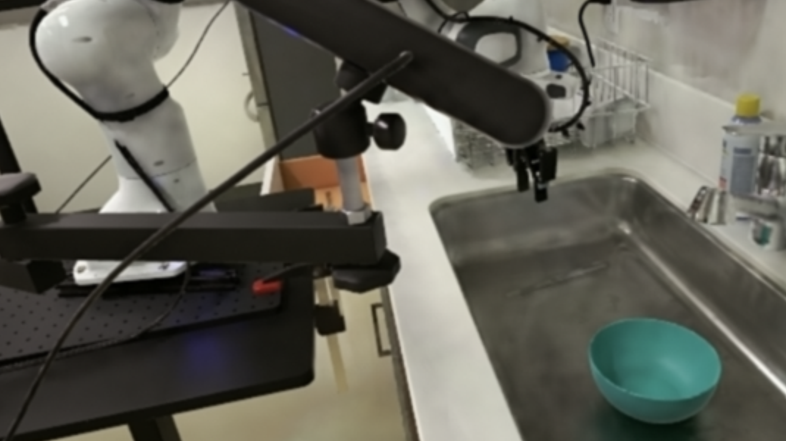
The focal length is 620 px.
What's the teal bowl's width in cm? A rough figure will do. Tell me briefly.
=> Somewhere near 17 centimetres.
